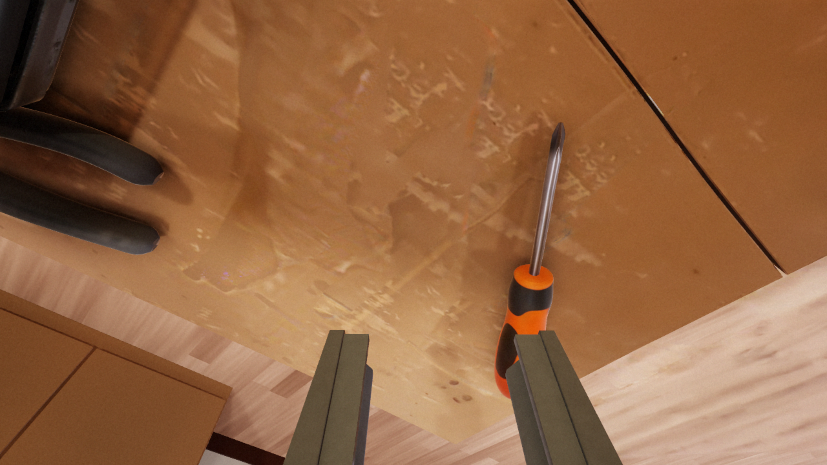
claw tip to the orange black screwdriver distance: 82 millimetres
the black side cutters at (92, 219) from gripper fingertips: 169 millimetres
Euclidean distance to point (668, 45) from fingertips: 139 millimetres
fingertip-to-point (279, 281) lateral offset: Left by 84 millimetres
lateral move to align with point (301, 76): Left by 53 millimetres
